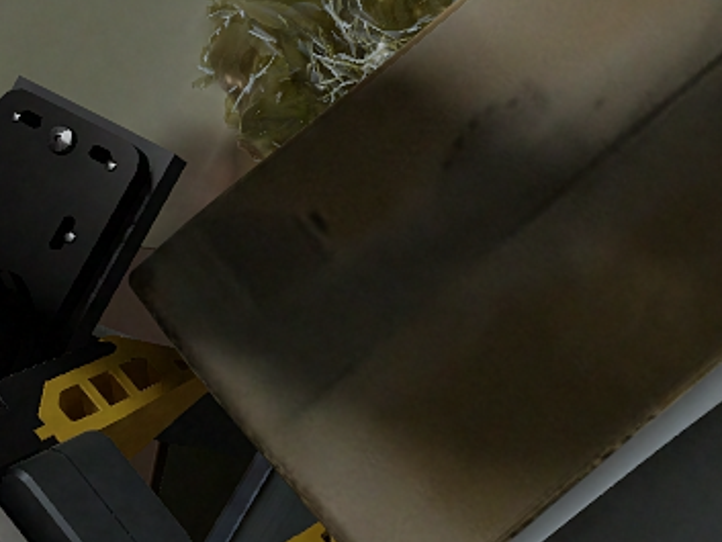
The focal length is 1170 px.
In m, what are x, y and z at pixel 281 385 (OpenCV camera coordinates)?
(-0.021, 0.032, 0.327)

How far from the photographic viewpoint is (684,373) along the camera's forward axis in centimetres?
29.8

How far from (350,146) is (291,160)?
0.058ft

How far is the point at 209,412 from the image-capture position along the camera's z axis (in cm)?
67.9

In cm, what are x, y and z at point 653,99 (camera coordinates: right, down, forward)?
(8.1, -4.8, 32.0)

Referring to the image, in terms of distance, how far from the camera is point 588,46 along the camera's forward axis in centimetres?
32.8

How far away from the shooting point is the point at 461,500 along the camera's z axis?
1.008 ft

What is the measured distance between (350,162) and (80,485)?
12.1 centimetres

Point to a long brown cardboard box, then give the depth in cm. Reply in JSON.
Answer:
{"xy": [401, 262], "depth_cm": 32.7}

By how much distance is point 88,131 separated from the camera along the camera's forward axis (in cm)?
49.5

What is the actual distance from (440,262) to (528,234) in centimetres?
2.6

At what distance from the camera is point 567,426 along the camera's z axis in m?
0.30

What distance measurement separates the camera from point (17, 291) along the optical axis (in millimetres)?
477

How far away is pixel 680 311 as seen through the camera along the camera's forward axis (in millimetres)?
303
